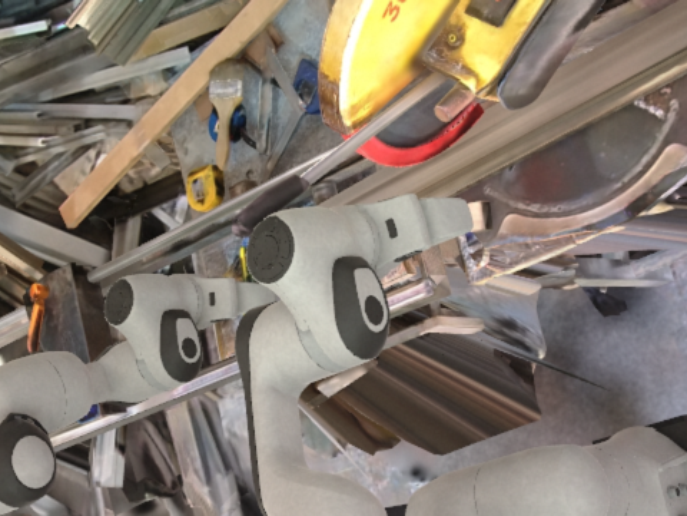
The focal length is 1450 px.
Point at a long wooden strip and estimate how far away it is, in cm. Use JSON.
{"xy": [251, 25], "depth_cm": 237.7}
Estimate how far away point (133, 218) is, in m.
3.041
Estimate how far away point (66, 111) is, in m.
2.698
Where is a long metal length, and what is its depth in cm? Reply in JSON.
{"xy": [115, 469], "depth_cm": 293.8}
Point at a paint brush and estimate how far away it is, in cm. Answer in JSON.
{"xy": [226, 85], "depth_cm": 239.7}
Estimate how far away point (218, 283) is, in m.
2.226
